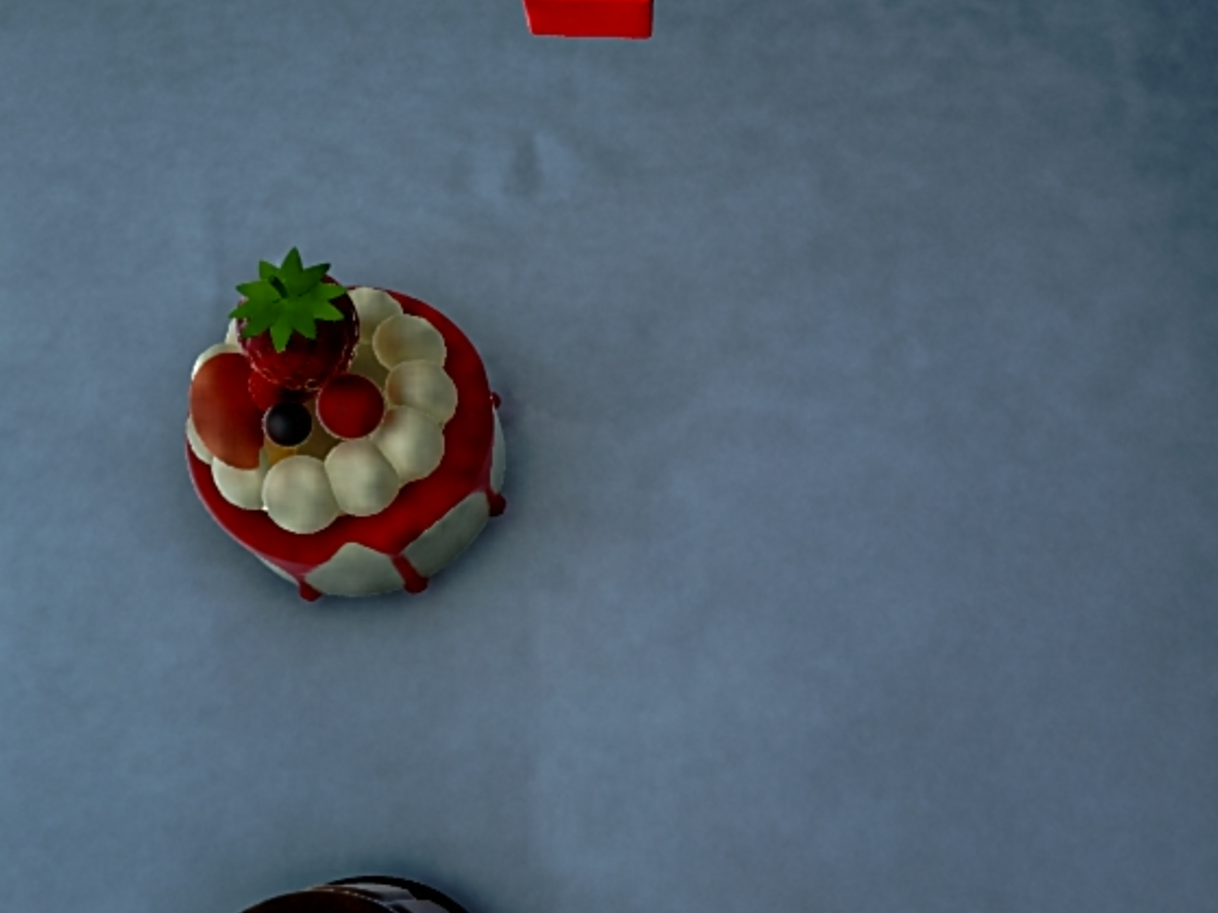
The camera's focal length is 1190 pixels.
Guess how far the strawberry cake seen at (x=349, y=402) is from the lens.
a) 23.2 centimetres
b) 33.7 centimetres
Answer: a
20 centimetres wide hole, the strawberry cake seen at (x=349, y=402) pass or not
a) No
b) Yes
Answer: b
